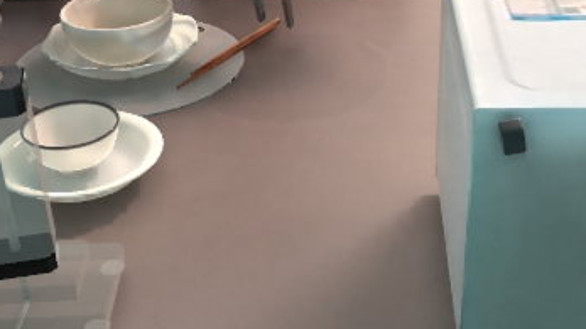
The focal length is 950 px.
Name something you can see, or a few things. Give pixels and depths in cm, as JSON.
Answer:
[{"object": "white dark-rimmed bowl", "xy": [76, 127], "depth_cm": 118.9}, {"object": "large white bowl", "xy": [112, 19], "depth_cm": 143.9}]

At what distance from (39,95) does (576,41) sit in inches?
31.53

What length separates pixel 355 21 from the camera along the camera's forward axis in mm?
1523

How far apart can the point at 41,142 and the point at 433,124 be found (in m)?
0.493

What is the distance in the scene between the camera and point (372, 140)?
120.0 cm

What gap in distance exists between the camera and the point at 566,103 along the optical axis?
70.8 cm

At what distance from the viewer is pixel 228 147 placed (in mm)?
1201

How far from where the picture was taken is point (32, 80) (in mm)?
1377

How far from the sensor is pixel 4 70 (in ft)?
2.763

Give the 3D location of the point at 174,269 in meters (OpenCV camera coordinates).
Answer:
(-0.123, 0.109, 0.996)

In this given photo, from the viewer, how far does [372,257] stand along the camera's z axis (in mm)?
998

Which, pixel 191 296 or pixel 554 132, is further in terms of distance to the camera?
pixel 191 296

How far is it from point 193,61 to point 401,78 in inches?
12.20

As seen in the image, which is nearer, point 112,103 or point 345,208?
point 345,208

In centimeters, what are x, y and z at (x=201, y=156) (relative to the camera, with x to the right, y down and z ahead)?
(-11.3, -1.1, 118.6)

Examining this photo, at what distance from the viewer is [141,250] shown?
1026 mm

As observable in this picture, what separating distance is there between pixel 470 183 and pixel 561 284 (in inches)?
5.10

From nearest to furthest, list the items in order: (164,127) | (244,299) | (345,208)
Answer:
(244,299) < (345,208) < (164,127)
